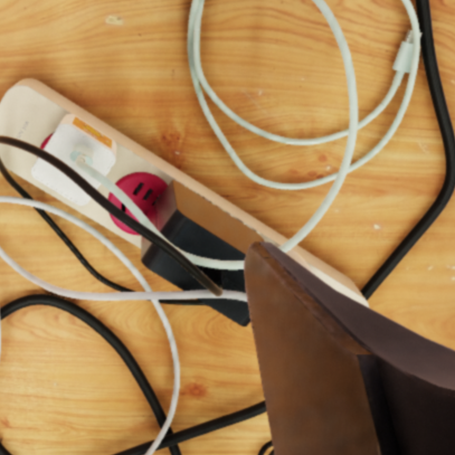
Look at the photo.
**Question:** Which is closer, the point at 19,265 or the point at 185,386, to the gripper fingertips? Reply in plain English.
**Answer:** The point at 19,265 — that one's closer.

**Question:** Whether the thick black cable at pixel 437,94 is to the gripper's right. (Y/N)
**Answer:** Y

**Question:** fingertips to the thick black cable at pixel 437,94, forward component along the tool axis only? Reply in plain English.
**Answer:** About 16.5 centimetres.

